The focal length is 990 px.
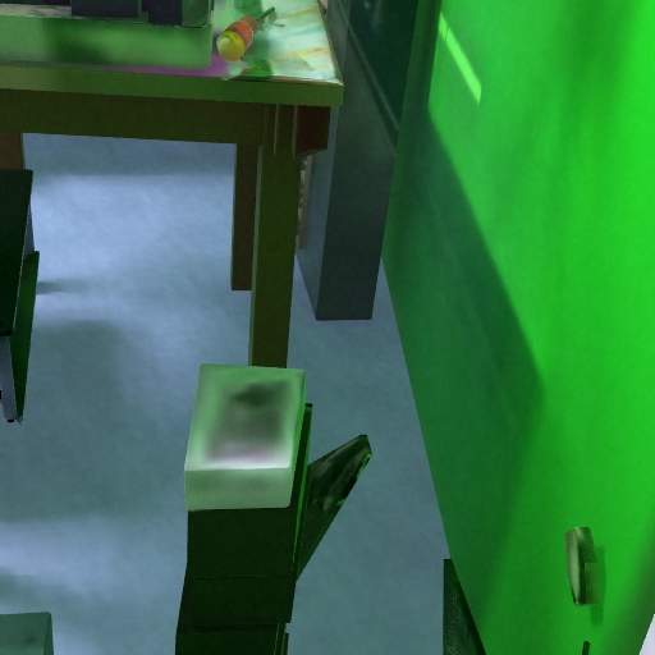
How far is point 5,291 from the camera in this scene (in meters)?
1.519

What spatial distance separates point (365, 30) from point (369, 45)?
3.0 cm

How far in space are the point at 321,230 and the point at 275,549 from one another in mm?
1258

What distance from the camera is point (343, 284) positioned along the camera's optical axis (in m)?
2.090

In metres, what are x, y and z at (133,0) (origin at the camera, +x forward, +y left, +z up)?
(1.015, 0.199, 0.335)

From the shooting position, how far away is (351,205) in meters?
1.991

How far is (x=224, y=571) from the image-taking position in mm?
873

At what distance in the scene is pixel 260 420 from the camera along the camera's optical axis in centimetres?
87.8

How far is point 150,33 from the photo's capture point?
0.983 meters

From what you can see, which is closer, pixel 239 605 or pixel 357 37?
pixel 239 605

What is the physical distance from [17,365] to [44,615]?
0.550 m

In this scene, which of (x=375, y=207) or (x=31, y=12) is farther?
(x=375, y=207)

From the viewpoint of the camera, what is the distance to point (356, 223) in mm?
2015

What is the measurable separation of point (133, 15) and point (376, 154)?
0.963 meters

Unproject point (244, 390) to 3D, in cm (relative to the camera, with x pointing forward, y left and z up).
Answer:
(92.4, 7.7, -5.9)

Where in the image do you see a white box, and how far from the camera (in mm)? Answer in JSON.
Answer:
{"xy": [247, 461], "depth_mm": 822}

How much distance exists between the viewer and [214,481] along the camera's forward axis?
81.8 cm

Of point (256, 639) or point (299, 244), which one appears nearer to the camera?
point (256, 639)
